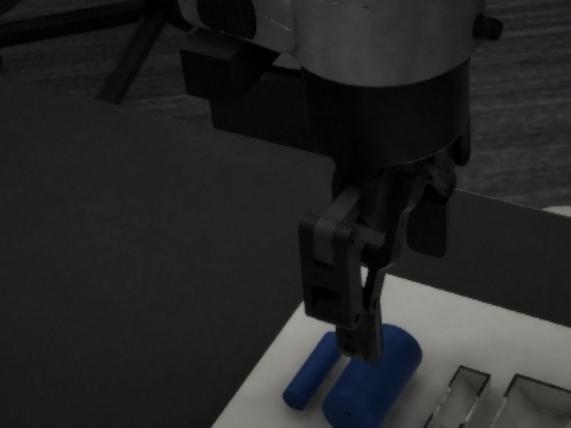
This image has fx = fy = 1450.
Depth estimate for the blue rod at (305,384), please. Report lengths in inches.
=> Around 31.0in
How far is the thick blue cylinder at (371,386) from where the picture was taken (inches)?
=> Around 29.9in
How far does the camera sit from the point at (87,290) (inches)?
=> Around 35.1in
